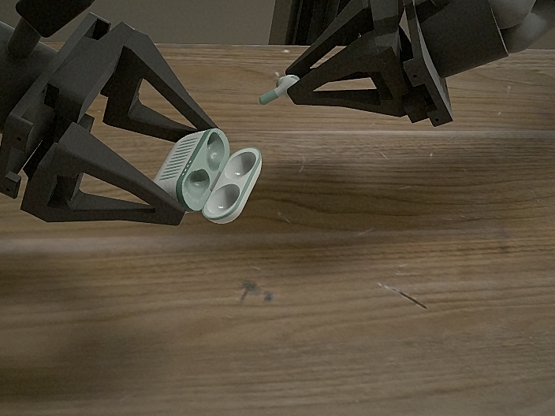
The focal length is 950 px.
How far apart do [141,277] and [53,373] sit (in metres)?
0.094

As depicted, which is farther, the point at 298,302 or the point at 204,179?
the point at 298,302

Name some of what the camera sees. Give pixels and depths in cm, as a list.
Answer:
- white earbud case [182,172]: 52.7 cm

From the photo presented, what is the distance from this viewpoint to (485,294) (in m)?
0.697

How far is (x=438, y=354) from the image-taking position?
65.7 cm

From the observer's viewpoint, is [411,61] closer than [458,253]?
Yes

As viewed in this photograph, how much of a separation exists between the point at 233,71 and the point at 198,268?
0.213m

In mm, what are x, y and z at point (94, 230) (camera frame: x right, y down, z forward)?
(-131, 16, 686)

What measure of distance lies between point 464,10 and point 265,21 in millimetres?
1688

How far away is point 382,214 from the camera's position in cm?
73.3

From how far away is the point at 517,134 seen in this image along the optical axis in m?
0.814

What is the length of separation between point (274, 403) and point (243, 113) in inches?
10.51

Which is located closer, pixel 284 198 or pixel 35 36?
pixel 35 36

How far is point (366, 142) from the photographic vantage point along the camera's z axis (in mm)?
783

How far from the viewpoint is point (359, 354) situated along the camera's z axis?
2.128ft

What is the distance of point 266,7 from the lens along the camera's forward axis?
228.2cm

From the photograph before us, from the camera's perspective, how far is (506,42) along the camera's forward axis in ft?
2.003

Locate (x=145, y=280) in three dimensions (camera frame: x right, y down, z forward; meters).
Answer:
(-0.092, 0.050, 0.664)
